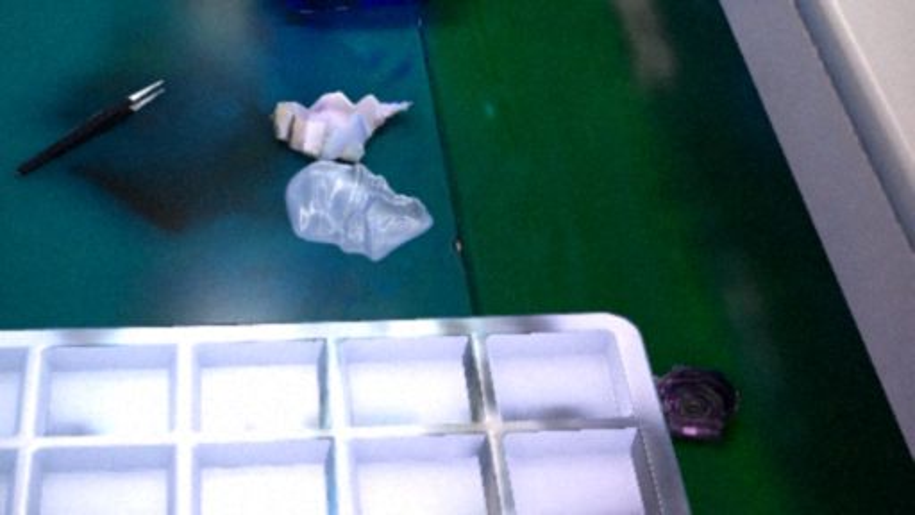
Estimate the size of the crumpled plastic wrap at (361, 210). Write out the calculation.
Real size: about 9.0 cm
Edges: (286, 187), (424, 231)
Apparent size = sqrt((424 - 286)^2 + (231 - 187)^2) = 145 px
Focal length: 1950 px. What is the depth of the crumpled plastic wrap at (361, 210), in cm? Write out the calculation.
Depth = focal length * real size / apparent size = 1950 * 9.0 / 145 = 121.0 cm
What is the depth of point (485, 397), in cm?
73.3
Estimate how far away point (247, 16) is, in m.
1.329
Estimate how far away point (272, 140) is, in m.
1.217
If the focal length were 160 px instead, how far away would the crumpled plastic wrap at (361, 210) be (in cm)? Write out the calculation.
Depth = focal length * real size / apparent size = 160 * 9.0 / 145 = 9.9 cm
